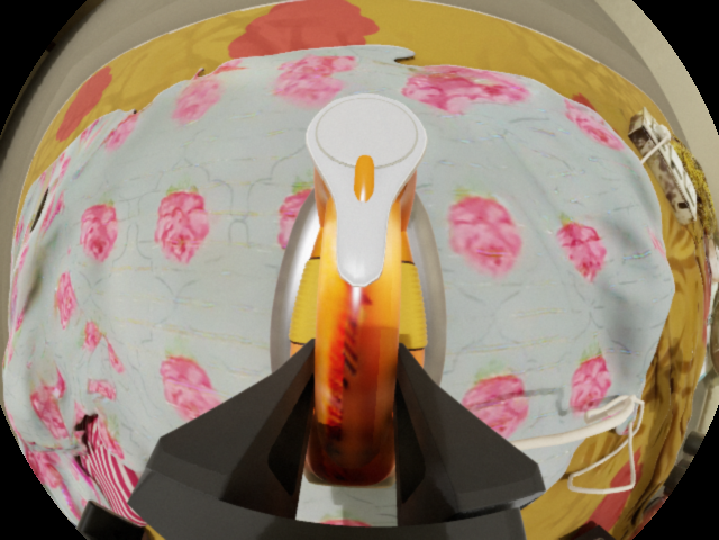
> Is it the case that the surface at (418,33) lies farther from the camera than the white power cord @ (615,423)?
Yes.
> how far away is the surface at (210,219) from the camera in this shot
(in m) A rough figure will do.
0.22 meters.
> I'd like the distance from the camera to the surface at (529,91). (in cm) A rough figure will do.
20 centimeters.
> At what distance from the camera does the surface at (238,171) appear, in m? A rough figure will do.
0.22 meters.
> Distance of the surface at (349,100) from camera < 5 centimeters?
No.
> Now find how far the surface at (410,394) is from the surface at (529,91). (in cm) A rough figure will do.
32 centimeters.
